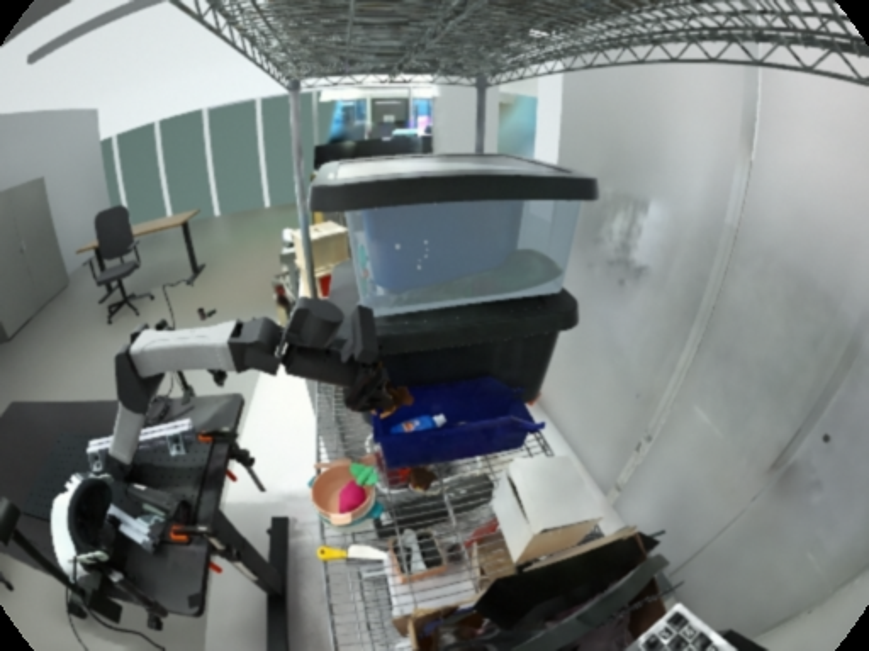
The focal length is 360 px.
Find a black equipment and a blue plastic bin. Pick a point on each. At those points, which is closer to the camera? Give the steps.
Black equipment: pixel (533, 599), depth ≈ 27.1 cm
Blue plastic bin: pixel (476, 404), depth ≈ 80.5 cm
Compare the depths: 27.1 < 80.5
Closer to the camera: black equipment
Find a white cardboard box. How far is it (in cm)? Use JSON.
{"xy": [552, 485], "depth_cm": 52.3}
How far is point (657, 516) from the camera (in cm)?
104.9
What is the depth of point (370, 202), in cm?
49.3
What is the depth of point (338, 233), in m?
1.129
